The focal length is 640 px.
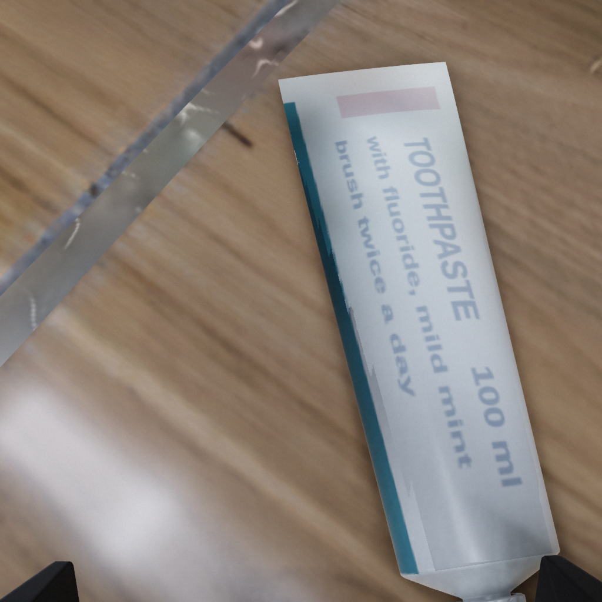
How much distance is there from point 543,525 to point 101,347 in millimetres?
129

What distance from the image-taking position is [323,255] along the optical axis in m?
0.184

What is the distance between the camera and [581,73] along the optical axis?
0.729 ft

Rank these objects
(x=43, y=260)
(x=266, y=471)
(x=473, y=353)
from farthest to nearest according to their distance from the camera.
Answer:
(x=43, y=260) → (x=266, y=471) → (x=473, y=353)

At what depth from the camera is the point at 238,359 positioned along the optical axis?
189mm

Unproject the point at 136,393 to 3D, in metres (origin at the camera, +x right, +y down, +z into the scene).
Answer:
(-0.048, 0.027, 0.185)

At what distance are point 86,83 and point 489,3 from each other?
0.148 metres

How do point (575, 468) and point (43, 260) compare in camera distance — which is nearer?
point (575, 468)

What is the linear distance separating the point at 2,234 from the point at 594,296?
7.31 inches

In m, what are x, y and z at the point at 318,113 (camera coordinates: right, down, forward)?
(0.006, -0.061, 0.206)

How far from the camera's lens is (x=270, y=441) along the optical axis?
181mm

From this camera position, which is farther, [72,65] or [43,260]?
[72,65]

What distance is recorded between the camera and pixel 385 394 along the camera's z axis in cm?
15.7

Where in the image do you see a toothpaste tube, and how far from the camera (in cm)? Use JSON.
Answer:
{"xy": [482, 461], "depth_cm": 14.3}

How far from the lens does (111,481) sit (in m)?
0.177

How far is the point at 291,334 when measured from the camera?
0.191m

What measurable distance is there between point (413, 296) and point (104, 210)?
0.343 feet

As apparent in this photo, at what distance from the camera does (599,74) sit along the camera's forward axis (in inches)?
8.74
